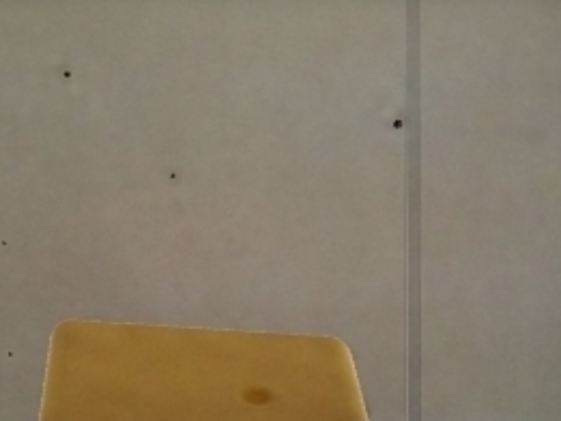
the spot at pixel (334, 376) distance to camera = 135 mm
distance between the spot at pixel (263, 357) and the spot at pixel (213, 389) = 9 mm
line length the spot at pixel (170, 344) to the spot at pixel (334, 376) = 18 mm
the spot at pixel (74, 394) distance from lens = 126 mm
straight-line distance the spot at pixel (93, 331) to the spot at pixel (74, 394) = 12 mm
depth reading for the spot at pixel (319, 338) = 142 mm
